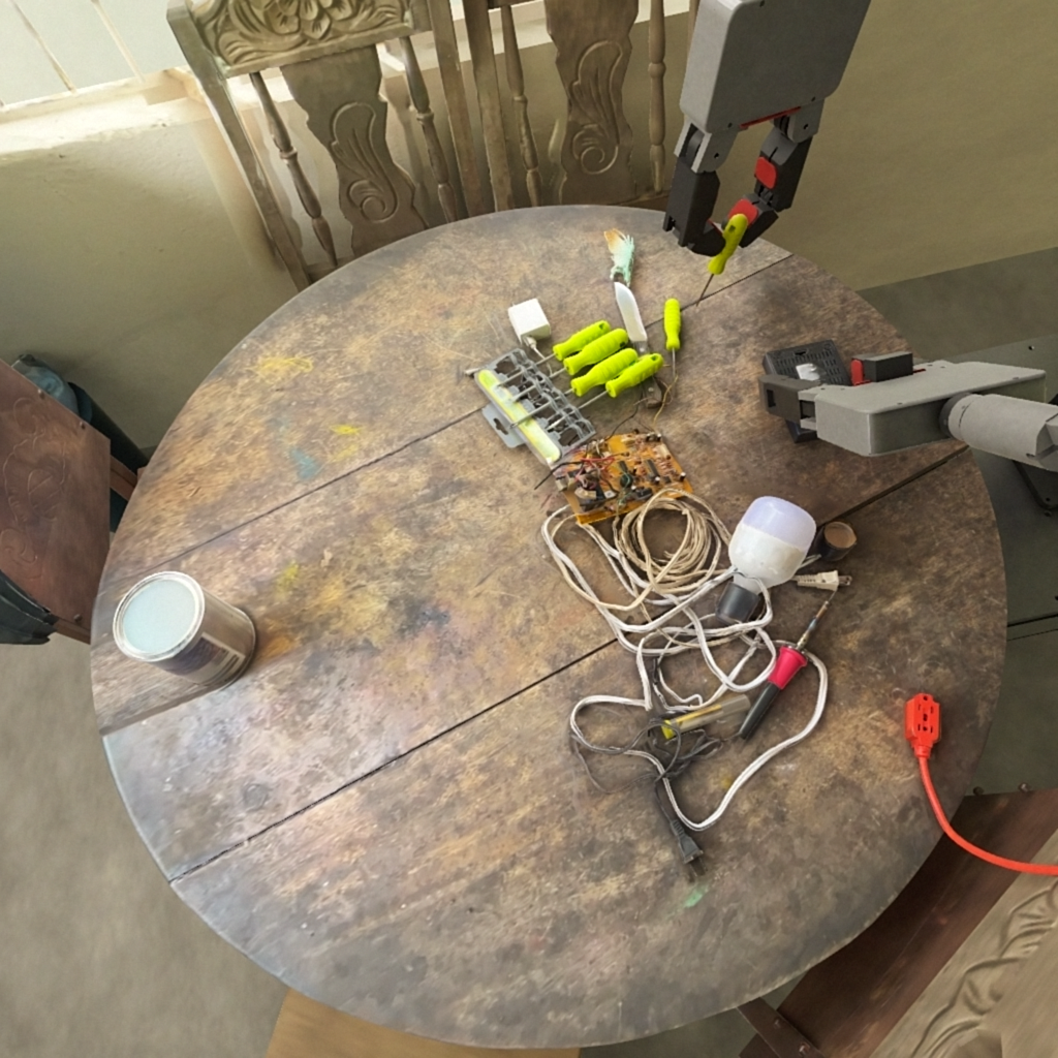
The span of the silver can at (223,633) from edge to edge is 4 inches.
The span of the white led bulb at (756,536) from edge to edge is 3 inches.
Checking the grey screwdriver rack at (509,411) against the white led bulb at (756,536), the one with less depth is the white led bulb.
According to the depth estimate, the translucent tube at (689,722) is 31 inches from the camera.
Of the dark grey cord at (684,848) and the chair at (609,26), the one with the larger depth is the chair.
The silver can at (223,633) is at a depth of 32 inches.
